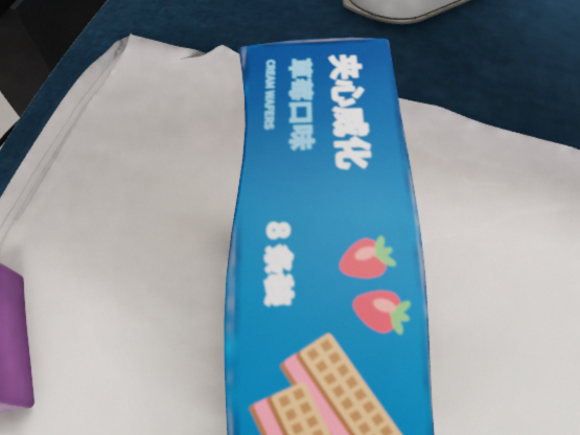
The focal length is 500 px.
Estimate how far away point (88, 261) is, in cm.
25.1
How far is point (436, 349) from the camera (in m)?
0.226
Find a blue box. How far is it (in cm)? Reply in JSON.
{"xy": [326, 129], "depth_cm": 15.0}
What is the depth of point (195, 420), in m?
0.218
